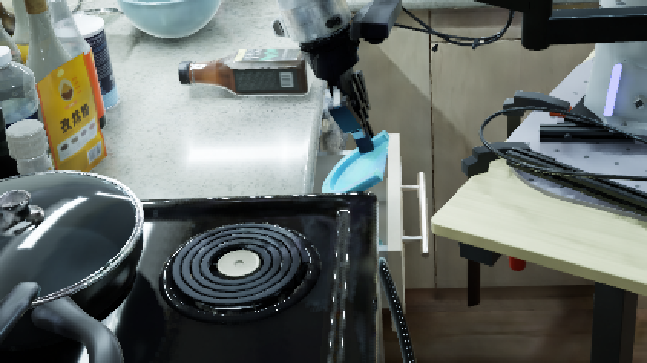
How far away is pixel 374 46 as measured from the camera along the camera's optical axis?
2015 millimetres

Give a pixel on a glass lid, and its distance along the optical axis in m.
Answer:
(13, 213), 1.055 m

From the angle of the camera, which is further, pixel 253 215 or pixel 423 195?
pixel 423 195

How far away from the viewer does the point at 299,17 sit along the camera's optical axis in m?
1.270

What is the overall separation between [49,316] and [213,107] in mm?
679

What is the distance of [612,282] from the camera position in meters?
1.074

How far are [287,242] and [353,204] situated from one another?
109mm

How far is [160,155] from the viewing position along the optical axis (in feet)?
4.818

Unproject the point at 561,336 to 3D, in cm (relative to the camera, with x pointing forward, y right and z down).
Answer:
(230.8, 56.1, 36.4)

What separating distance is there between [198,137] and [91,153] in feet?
0.545

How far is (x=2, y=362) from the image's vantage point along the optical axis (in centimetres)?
102.8

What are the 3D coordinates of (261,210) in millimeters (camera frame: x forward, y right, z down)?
(1224, -78, 36)

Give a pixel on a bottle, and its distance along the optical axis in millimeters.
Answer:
(244, 80), 1588 millimeters

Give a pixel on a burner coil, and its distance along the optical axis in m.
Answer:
(244, 277), 1.106 m

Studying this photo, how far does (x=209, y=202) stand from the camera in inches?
48.68

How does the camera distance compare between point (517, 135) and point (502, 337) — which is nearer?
point (517, 135)

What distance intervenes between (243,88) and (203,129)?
11.3 centimetres

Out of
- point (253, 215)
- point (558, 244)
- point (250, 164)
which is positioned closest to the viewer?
point (558, 244)

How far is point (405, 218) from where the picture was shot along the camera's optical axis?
2242 mm

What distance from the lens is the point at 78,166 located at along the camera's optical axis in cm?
141.9
